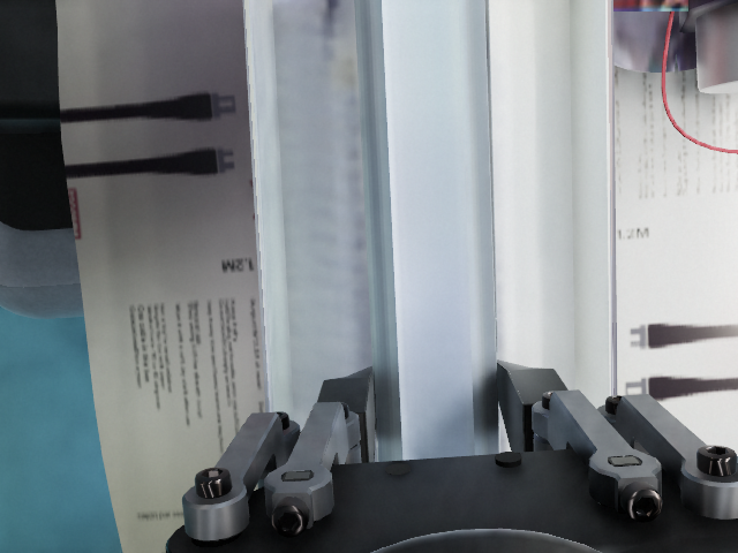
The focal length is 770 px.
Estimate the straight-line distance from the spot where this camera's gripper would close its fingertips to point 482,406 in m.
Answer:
0.03

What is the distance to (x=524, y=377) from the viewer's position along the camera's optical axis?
0.631 feet

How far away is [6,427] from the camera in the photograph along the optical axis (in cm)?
111.1

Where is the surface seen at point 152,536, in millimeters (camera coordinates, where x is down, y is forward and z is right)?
(112, 332, -93)

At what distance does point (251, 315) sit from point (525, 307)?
129 millimetres

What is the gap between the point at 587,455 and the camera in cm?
13.2

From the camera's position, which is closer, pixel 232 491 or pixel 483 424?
pixel 232 491

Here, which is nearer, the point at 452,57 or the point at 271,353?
the point at 452,57

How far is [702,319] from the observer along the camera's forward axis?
12.45 inches

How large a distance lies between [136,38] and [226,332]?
0.408ft

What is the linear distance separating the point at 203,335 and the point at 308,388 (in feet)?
0.31

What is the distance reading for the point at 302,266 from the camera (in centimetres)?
23.9

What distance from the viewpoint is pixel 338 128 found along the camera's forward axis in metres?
0.23

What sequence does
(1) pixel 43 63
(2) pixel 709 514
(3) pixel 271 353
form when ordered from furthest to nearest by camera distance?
(1) pixel 43 63
(3) pixel 271 353
(2) pixel 709 514

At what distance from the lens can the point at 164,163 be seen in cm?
31.5

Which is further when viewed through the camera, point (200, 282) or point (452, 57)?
point (200, 282)

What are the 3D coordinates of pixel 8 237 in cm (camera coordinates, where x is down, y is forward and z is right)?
(-3.9, 78.2, -36.6)

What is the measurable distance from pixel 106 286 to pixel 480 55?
195mm

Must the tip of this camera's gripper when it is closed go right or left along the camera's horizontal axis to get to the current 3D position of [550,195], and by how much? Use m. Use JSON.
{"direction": "right", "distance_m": 0.036}

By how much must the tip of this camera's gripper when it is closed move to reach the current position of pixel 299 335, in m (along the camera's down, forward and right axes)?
(-0.011, 0.007, -0.042)

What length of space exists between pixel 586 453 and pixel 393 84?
104mm

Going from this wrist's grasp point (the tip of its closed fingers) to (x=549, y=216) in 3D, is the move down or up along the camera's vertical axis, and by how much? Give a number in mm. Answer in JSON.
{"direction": "up", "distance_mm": 48}

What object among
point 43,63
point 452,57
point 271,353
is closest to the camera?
point 452,57

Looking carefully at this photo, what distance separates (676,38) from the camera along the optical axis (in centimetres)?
30.4

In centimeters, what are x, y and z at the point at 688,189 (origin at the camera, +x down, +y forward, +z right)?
(-3.5, 31.0, 12.9)

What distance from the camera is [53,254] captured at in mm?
783

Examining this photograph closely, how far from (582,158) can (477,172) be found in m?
0.05
